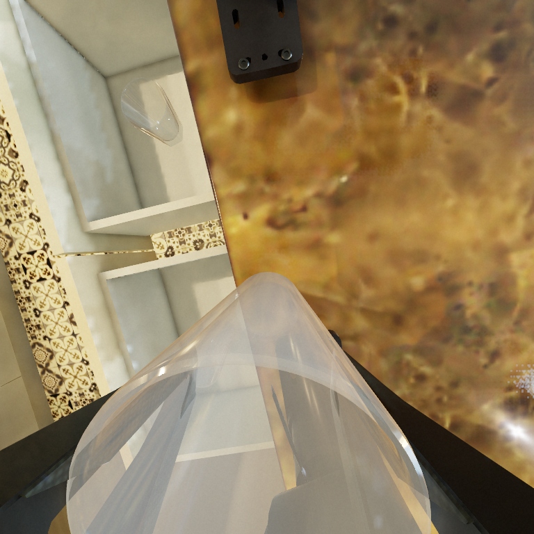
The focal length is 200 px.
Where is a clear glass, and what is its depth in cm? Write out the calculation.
Pixel: (147, 110)
Opposite edges: (131, 124), (170, 103)
Size in pixels = sqrt((170 - 131)^2 + (124 - 103)^2) = 44 px
Physical size: about 7.4 cm
Distance = focal length * physical size / size in pixels = 200 * 7.4 / 44 = 33.6 cm
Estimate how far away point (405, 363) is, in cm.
23.8
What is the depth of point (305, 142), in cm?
21.4
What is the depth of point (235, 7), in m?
0.176
